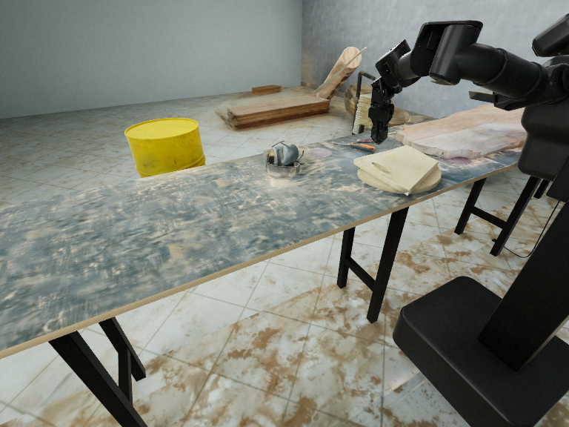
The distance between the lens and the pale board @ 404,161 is 115cm.
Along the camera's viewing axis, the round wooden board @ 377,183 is 105cm out.
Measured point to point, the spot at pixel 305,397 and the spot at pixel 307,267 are 92cm apart.
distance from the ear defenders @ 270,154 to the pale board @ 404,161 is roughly 56cm
